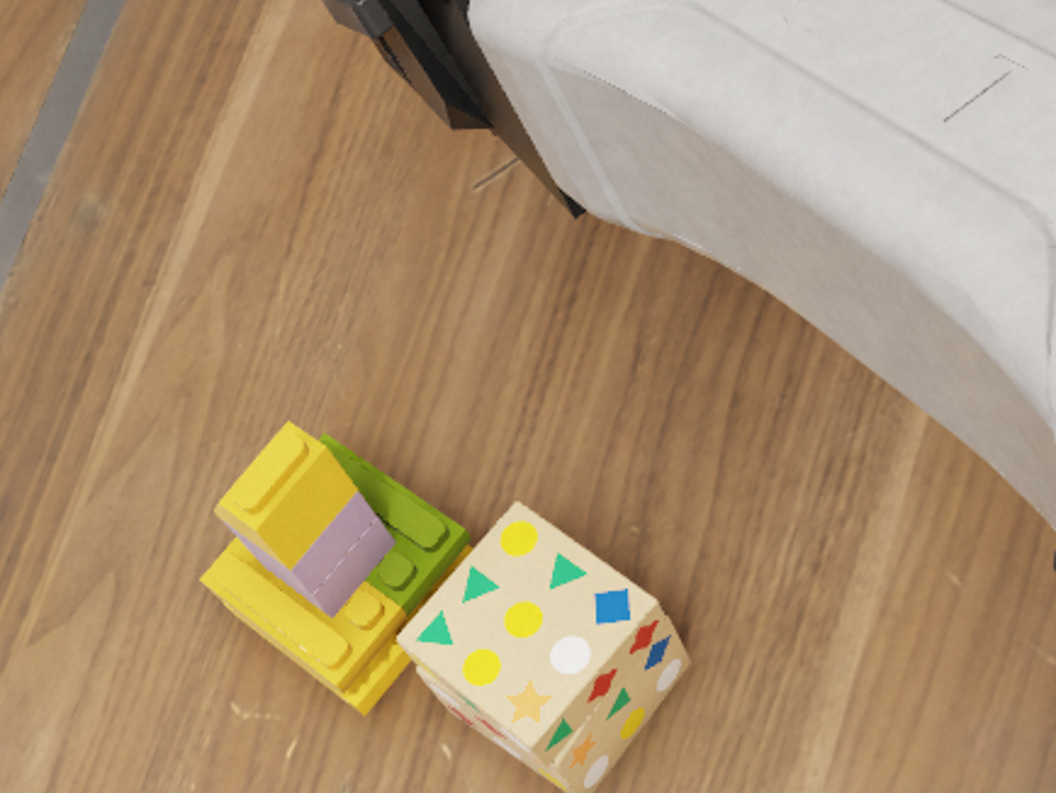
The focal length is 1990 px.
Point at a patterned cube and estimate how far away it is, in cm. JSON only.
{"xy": [485, 653], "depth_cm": 57.8}
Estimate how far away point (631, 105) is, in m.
0.327
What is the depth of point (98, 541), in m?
0.713
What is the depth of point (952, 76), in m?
0.274
